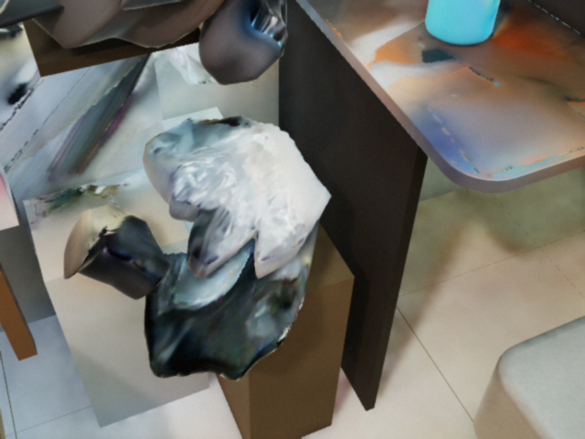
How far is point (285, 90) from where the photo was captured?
1215 mm

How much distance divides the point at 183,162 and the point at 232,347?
280 mm

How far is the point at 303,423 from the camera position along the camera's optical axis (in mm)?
1239

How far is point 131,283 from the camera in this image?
0.923 m

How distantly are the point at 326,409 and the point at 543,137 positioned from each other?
689 millimetres

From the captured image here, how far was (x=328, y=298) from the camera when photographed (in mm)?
990

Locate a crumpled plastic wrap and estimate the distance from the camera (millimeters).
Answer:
(239, 183), 940 millimeters

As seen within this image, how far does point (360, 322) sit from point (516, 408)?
0.287 metres

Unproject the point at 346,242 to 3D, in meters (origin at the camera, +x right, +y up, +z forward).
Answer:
(0.089, -0.038, 1.154)

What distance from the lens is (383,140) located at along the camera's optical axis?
922 mm

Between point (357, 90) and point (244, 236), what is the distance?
0.251 metres

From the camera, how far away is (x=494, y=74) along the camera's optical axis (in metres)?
0.804

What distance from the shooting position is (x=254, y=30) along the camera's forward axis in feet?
2.256

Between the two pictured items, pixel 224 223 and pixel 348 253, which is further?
pixel 348 253

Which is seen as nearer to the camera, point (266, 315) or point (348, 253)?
point (266, 315)

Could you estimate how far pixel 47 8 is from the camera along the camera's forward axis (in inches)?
25.67

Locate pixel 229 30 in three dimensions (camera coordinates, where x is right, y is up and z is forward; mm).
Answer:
(-61, 184, 684)

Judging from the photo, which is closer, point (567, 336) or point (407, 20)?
point (407, 20)
